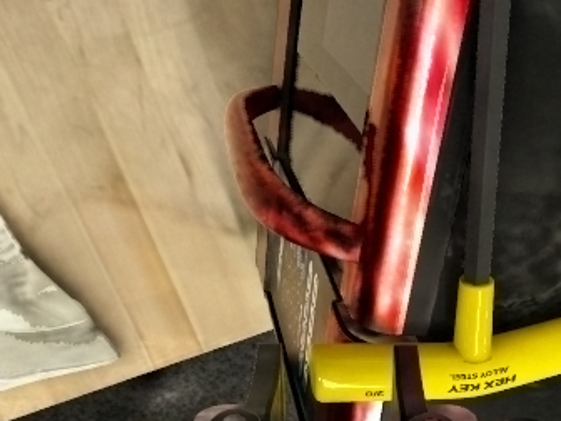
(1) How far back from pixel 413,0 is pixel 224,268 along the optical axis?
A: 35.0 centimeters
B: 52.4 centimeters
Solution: A: 35.0 centimeters
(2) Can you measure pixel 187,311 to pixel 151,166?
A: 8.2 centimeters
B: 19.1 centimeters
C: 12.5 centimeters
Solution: C: 12.5 centimeters
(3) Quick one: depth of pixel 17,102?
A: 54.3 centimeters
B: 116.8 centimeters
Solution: A: 54.3 centimeters
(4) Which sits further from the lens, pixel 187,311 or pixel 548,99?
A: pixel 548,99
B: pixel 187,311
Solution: B: pixel 187,311
